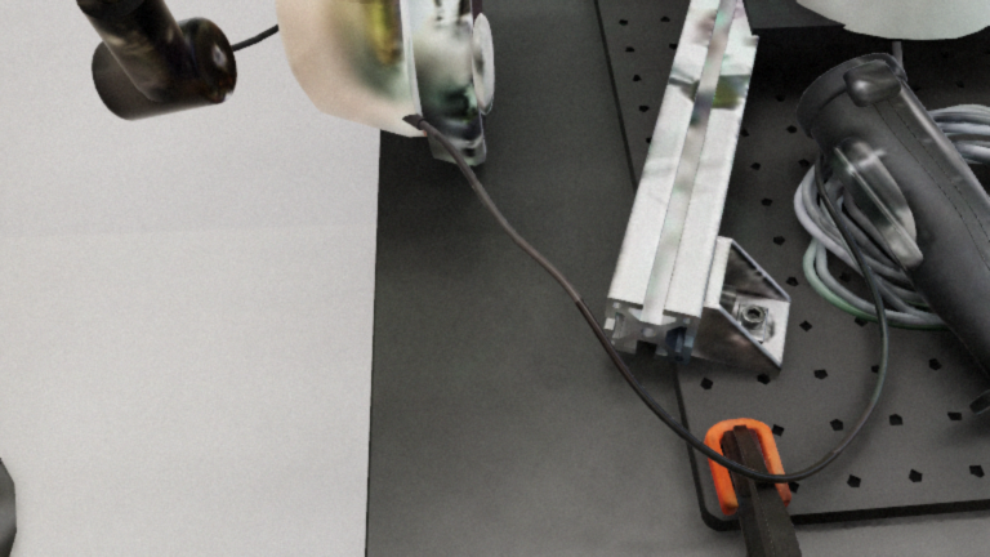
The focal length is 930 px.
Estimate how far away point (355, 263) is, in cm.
143.7
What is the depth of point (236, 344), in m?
1.358
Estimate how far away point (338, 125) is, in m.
1.616
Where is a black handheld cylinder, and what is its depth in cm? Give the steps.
Position in the image: (882, 114)
Edges: (884, 241), (975, 176)
Span in the image = sqrt((975 - 884)^2 + (241 - 176)^2) = 112 px
Physical span: about 4.9 cm
Depth = focal length * physical span / span in the image = 930 * 4.9 / 112 = 40.7 cm
